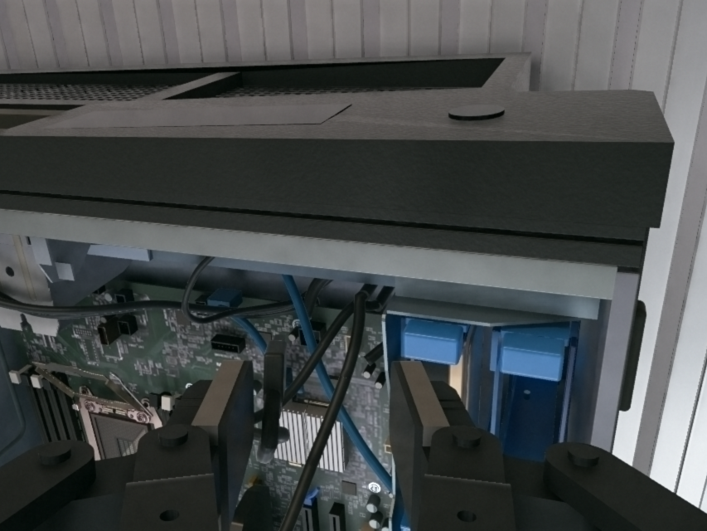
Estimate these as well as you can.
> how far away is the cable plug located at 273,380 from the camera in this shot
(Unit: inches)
6.4 in
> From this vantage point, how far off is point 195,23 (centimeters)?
35.5 cm
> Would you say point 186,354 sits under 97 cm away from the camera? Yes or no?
Yes
